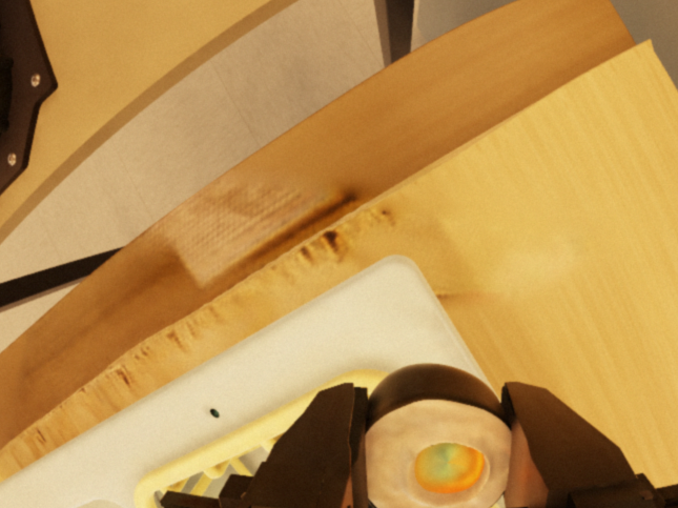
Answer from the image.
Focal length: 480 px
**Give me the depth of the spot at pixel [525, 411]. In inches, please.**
About 3.4 inches.

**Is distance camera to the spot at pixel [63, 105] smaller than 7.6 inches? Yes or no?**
no

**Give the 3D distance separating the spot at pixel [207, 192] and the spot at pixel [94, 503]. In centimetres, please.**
My estimate is 21.5 centimetres.

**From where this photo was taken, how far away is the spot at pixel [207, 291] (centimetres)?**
Depth: 26.0 centimetres.

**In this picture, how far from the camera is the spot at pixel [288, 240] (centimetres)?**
Maybe 25.0 centimetres.

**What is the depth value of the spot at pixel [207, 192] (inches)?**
About 9.9 inches from the camera.

